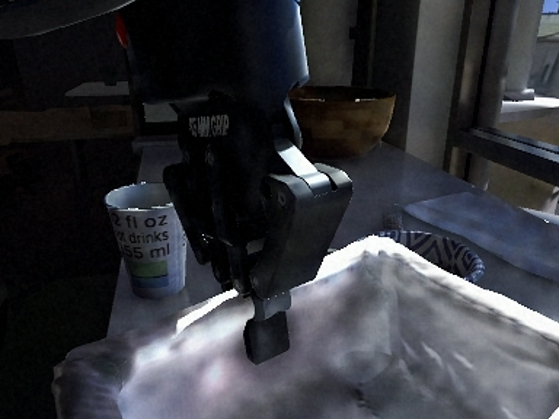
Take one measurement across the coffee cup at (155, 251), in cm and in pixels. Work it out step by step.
Actual size ≈ 13.4 cm
Opposite edges: (133, 184), (169, 295)
Apparent size = √((169 - 133)² + (295 - 184)²) = 117 px
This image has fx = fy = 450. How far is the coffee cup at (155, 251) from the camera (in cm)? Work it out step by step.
Distance from the camera = focal length × actual size / apparent size = 450 × 13.4 / 117 = 51.5 cm
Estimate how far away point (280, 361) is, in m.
0.234
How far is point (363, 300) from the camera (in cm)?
25.7
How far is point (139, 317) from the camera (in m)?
0.470
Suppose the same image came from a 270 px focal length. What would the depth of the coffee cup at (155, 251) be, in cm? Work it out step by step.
Distance from the camera = focal length × actual size / apparent size = 270 × 13.4 / 117 = 30.9 cm
